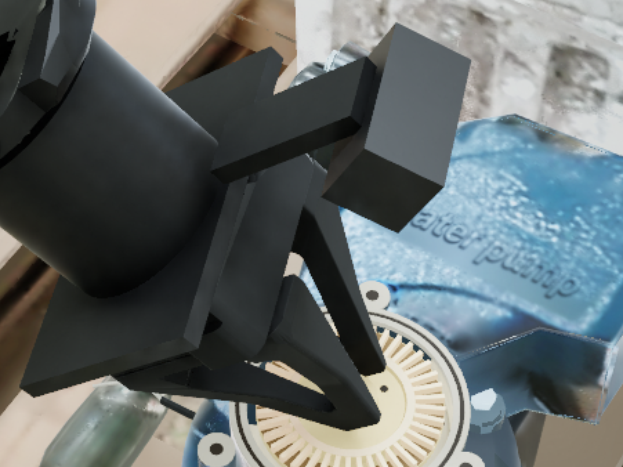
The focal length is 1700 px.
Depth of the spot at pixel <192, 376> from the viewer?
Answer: In camera coordinates, the spot at pixel <192, 376> has a depth of 503 mm.
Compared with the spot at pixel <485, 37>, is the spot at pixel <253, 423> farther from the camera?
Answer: nope
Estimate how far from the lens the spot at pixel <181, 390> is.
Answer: Along the camera's viewing axis, the spot at pixel <181, 390> is 502 mm out.
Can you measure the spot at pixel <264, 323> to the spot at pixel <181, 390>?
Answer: The distance separating the spot at pixel <264, 323> and the spot at pixel <181, 390> is roughly 55 mm.
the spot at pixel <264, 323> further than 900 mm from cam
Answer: nope
